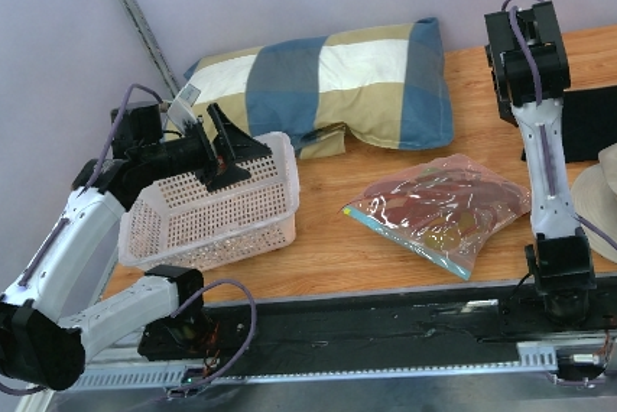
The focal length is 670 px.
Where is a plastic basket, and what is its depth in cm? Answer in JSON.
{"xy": [155, 195], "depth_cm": 142.4}
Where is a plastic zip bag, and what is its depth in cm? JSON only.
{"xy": [461, 197], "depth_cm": 112.8}
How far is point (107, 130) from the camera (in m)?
1.524
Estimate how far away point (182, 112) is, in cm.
107.2
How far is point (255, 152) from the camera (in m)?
1.072
